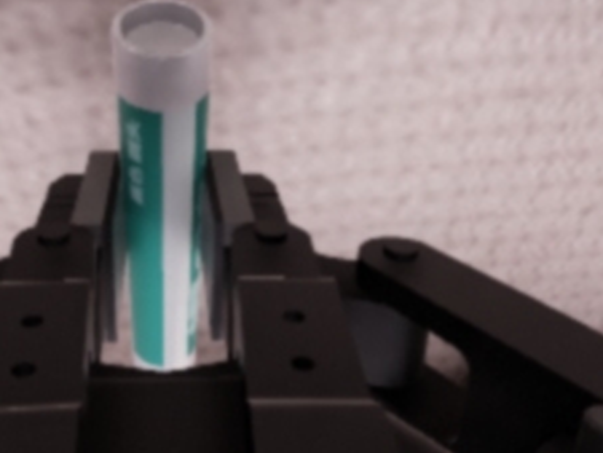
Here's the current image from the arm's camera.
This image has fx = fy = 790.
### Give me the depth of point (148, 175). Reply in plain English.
Its depth is about 137 millimeters.

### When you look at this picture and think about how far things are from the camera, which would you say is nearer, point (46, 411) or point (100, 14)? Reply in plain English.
It's point (46, 411).

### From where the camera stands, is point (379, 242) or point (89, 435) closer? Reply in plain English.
Point (89, 435) is nearer.

